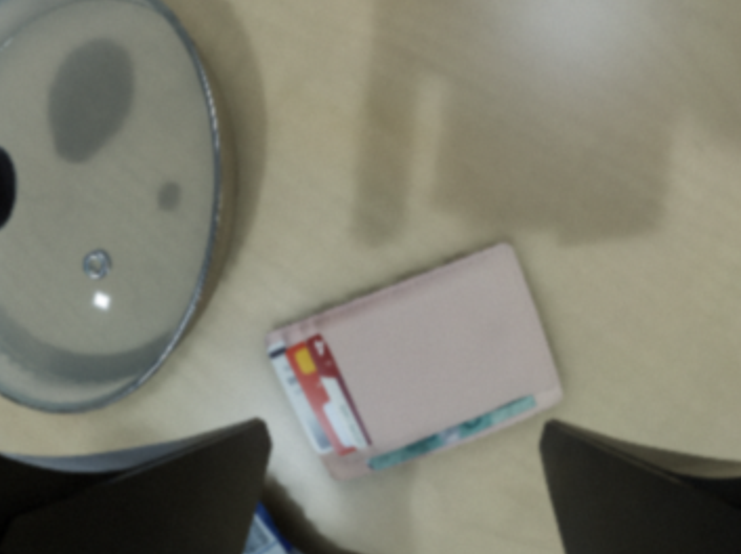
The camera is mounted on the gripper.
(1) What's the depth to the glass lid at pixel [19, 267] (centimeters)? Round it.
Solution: 15 cm
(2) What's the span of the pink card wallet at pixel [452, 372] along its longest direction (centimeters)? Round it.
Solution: 11 cm
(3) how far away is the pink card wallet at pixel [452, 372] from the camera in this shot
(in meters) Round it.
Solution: 0.20 m
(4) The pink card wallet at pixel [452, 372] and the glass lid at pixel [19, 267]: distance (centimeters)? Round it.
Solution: 18 cm
